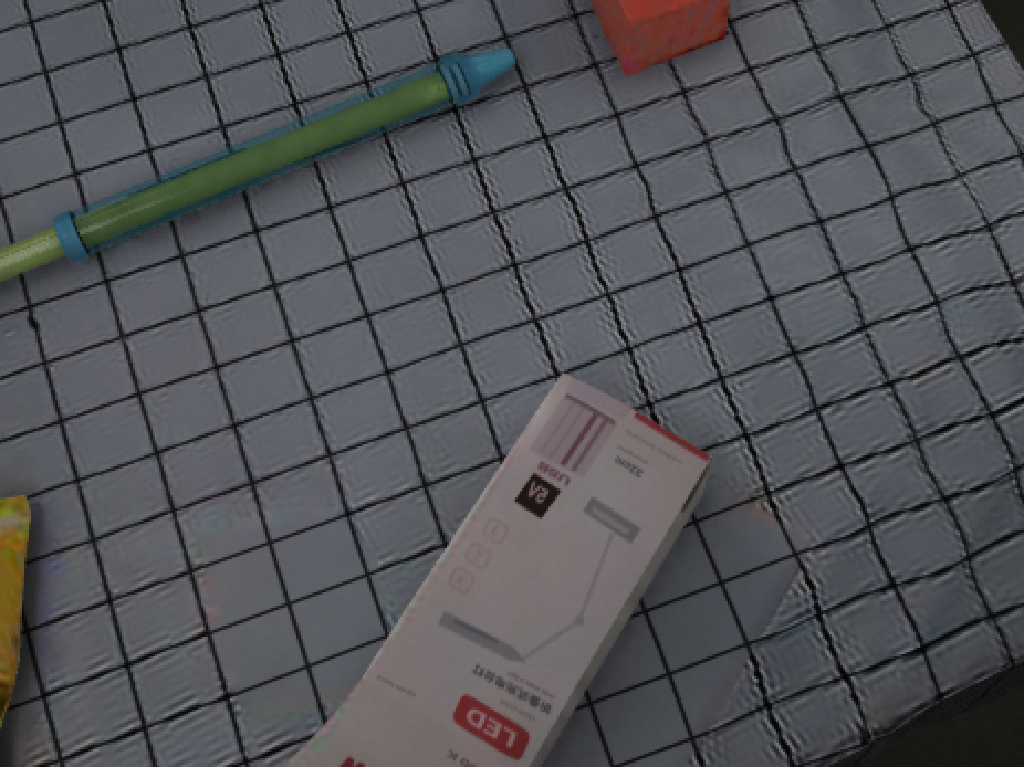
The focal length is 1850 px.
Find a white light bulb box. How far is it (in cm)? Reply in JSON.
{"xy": [602, 498], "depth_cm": 101.2}
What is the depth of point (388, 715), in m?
0.964
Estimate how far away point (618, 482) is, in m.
1.016
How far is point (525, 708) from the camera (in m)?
0.968
